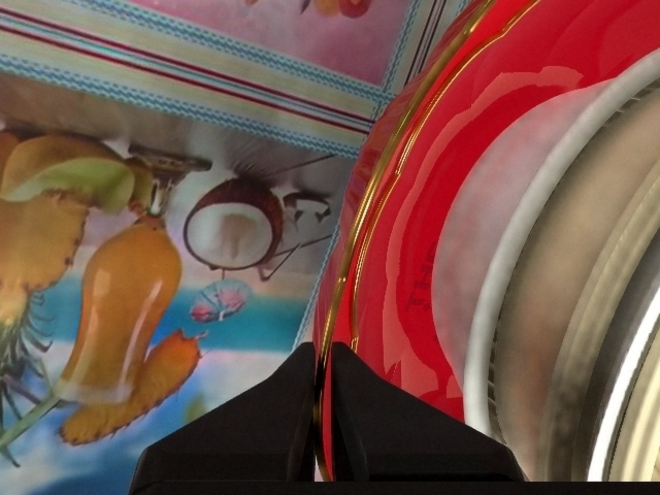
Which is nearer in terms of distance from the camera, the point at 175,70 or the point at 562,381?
the point at 562,381

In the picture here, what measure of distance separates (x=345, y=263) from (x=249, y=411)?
4.2cm

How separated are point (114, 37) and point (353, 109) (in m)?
0.081

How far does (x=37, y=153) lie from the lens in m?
0.201

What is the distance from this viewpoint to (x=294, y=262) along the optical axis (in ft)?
0.856

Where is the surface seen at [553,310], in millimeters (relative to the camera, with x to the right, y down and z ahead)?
(45, 13, 162)

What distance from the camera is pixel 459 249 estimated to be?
19.8 cm

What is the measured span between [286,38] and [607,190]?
0.109 metres

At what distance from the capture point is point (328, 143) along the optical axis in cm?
25.1

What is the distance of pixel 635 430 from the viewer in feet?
0.446

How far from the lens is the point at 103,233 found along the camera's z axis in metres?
0.220

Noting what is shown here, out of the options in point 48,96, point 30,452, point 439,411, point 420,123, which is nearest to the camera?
point 439,411

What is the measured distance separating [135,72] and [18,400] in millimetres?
98

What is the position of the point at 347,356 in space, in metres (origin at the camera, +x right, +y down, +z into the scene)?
(0.003, 0.022, 0.157)

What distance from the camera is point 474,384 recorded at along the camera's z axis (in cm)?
17.9

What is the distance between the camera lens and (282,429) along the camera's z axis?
109mm

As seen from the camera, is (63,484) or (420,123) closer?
(420,123)
